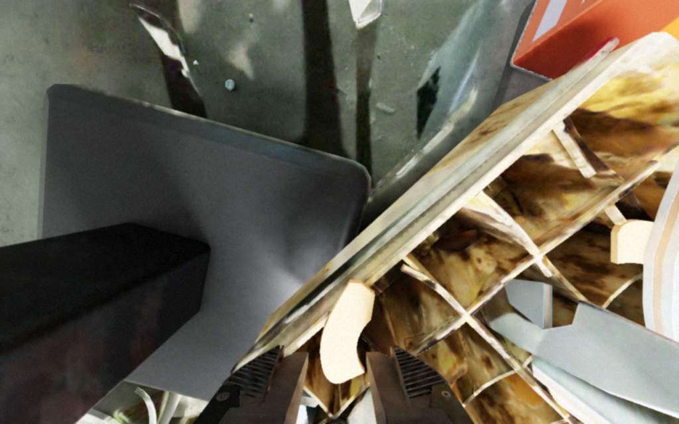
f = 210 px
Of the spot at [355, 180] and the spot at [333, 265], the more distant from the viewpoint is the spot at [355, 180].
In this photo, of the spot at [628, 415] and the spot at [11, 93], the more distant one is the spot at [11, 93].
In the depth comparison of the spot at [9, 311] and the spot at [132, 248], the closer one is the spot at [9, 311].
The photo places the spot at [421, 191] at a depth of twenty-two centimetres.
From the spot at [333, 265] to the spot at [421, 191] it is thirteen centimetres.
